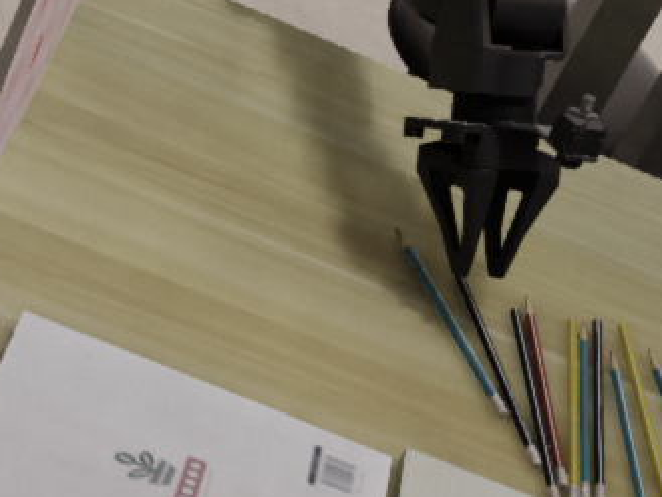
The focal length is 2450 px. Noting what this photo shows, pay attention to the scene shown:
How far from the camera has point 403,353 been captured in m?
1.604

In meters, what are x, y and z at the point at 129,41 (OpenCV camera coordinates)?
(-0.143, -0.147, 1.749)

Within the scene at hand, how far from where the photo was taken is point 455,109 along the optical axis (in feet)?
5.271

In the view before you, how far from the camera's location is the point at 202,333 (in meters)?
1.536

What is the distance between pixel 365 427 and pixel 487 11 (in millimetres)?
280

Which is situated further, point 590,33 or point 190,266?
point 590,33

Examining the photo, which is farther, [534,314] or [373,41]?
[373,41]

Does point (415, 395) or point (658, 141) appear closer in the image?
point (415, 395)

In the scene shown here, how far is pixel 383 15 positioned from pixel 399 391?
191.3 centimetres

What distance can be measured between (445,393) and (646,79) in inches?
43.30

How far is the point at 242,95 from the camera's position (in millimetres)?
1755

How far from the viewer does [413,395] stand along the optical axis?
5.167ft

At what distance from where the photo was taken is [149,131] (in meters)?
1.676

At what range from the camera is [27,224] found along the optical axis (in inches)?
60.90

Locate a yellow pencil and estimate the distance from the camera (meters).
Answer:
[570,363], 1.662 meters

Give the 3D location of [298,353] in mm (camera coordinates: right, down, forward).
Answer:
(-20, 66, 1560)

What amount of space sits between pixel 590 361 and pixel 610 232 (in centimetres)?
16.5

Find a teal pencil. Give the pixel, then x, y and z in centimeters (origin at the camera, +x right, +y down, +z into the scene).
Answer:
(431, 288), at (6.8, 2.7, 166.0)

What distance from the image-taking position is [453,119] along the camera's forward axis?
160.8cm
